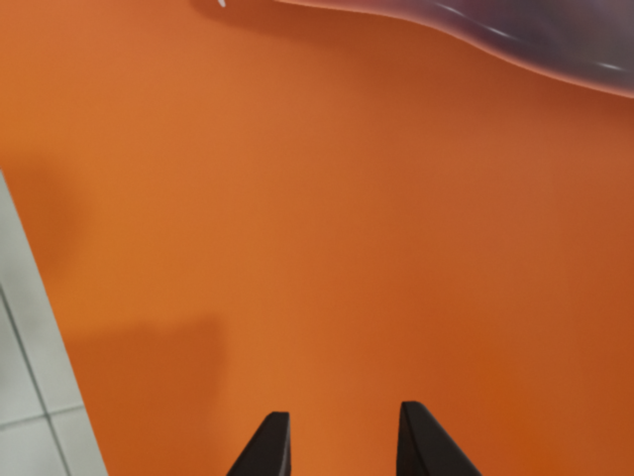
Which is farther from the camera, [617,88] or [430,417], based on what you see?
[617,88]

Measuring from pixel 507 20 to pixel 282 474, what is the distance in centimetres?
11.2

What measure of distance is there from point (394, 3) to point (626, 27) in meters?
0.049

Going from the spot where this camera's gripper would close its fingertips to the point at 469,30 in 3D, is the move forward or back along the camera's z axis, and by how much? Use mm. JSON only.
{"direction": "forward", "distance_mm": 51}

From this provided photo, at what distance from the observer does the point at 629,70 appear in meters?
0.163

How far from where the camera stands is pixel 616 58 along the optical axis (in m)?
0.161

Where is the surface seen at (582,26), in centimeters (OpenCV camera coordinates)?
(5.7, -4.5, 16.0)

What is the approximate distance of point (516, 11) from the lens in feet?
0.529

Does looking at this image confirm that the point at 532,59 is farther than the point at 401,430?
Yes

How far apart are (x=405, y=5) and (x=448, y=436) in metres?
0.100

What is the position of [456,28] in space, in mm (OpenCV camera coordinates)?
(31, -46, 164)

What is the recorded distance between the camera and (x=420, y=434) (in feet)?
0.309

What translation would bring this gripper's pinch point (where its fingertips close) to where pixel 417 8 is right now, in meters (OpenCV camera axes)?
(0.018, -0.080, 0.048)

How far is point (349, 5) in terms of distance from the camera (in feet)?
0.540

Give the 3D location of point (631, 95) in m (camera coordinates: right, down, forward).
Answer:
(0.072, -0.033, 0.172)

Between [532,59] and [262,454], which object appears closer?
[262,454]

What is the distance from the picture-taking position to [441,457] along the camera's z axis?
0.088 m

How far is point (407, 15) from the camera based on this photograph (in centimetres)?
16.3

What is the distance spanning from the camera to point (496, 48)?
16.7cm

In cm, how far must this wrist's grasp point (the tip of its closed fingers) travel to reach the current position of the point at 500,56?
9.9

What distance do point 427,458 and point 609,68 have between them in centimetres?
11.1

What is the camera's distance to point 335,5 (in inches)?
6.54

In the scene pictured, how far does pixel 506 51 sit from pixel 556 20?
12 millimetres

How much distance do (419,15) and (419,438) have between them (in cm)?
10.1
